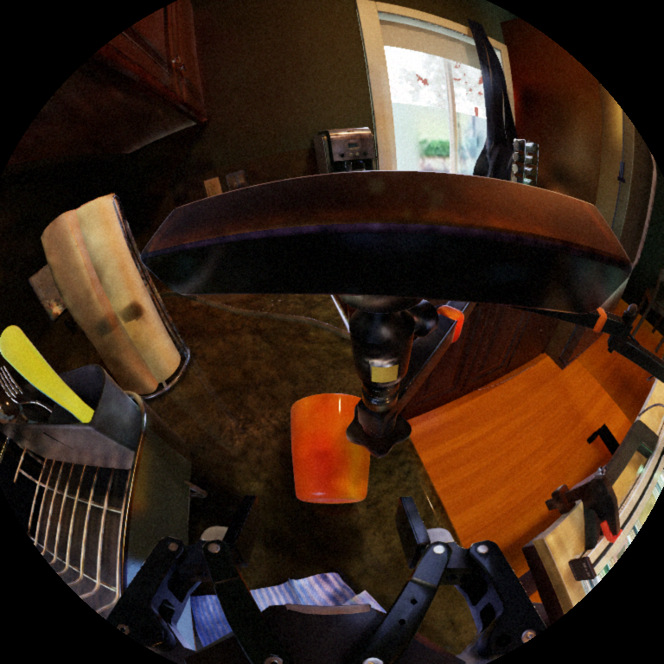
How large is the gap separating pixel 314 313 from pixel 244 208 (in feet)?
1.168

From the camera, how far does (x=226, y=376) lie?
334 mm

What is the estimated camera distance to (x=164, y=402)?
303 millimetres

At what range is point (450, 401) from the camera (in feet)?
3.997

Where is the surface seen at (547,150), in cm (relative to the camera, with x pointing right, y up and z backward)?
(121.0, 102.1, -77.0)

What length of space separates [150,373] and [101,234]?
21.2cm

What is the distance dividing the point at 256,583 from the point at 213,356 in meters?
0.321

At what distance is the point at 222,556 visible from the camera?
6.5 cm

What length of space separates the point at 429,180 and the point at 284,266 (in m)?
0.050

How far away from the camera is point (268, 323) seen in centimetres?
41.9

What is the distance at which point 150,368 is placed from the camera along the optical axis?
0.307 meters

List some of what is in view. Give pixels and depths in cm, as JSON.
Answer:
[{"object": "paper towel stand", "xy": [125, 221], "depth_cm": 23.3}, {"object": "paper towel roll", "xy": [105, 268], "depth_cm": 21.5}, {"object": "yellow utensil", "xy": [54, 385], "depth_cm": 9.4}, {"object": "power cord", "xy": [218, 306], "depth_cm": 38.3}]

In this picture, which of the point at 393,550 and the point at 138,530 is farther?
the point at 393,550

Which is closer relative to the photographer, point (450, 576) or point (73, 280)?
point (450, 576)

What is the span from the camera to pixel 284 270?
73 mm

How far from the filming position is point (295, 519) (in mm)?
184

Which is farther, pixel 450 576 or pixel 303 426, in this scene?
pixel 303 426

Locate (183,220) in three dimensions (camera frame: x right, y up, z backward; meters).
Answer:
(-0.056, 0.042, -0.078)
